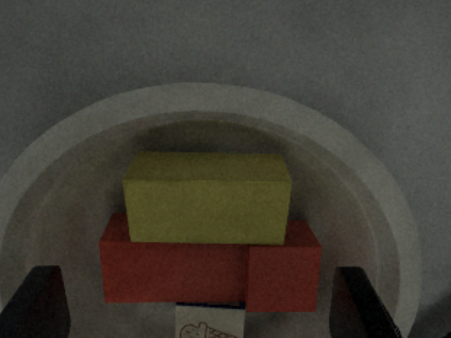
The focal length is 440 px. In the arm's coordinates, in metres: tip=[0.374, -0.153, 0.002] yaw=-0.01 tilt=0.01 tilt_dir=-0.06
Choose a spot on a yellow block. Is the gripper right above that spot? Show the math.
Yellow block: pixel (155, 190)
Going straight down, the gripper lands at: (205, 212)
Gap right in the image ≈ -0.017 m
Gap up in the image ≈ 0.010 m
Image right, in the arm's axes = (cos(yaw), sin(yaw)) = (cos(-0.01), sin(-0.01)) = (1.000, -0.010)
Image up, in the arm's axes = (-sin(yaw), cos(yaw)) = (0.010, 1.000)
Move = gap right × image right + gap up × image up = -0.017 × (1.000, -0.010) + 0.010 × (0.010, 1.000) = (-0.017, 0.010) m
Goal = tip + move = (0.374, -0.153) + (-0.017, 0.010) = (0.357, -0.143) m
Length of the move = √((-0.017)² + 0.010²) = 0.01972 m
Lined up (within 0.02 m)? 0.01972 < 0.02, so yes
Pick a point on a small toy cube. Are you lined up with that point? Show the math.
Small toy cube: pixel (222, 334)
Going straight down, the gripper lands at: (205, 212)
Gap right in the image ≈ 0.007 m
Gap up in the image ≈ -0.057 m
Image right, in the arm's axes = (cos(yaw), sin(yaw)) = (cos(-0.01), sin(-0.01)) = (1.000, -0.010)
Image up, in the arm's axes = (-sin(yaw), cos(yaw)) = (0.010, 1.000)
Move = gap right × image right + gap up × image up = 0.007 × (1.000, -0.010) + (-0.057) × (0.010, 1.000) = (0.006, -0.057) m
Goal = tip + move = (0.374, -0.153) + (0.006, -0.057) = (0.380, -0.210) m
Length of the move = √(0.006² + (-0.057)²) = 0.057 m
Lined up (within 0.02 m)? 0.057 ≥ 0.02, so no
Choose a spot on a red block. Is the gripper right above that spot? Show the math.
Red block: pixel (298, 267)
Going straight down, the gripper lands at: (205, 212)
Gap right in the image ≈ 0.036 m
Gap up in the image ≈ -0.025 m
Image right, in the arm's axes = (cos(yaw), sin(yaw)) = (cos(-0.01), sin(-0.01)) = (1.000, -0.010)
Image up, in the arm's axes = (-sin(yaw), cos(yaw)) = (0.010, 1.000)
Move = gap right × image right + gap up × image up = 0.036 × (1.000, -0.010) + (-0.025) × (0.010, 1.000) = (0.036, -0.025) m
Goal = tip + move = (0.374, -0.153) + (0.036, -0.025) = (0.410, -0.178) m
Length of the move = √(0.036² + (-0.025)²) = 0.044 m
Lined up (within 0.02 m)? 0.044 ≥ 0.02, so no
